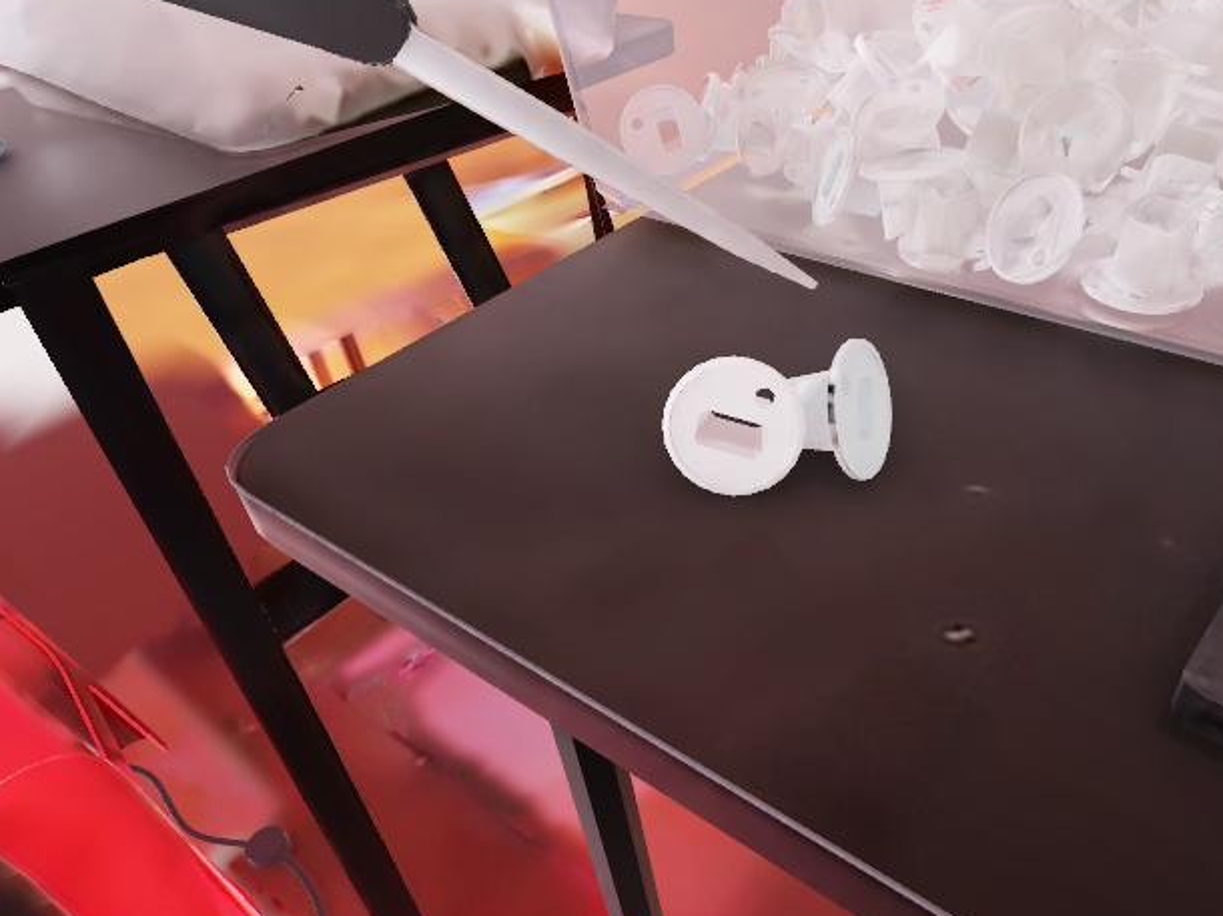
viewer distance to the white plastic flanged disc located at [758, 468] - 216 mm
the white plastic flanged disc located at [758, 468] est. width - 33 mm
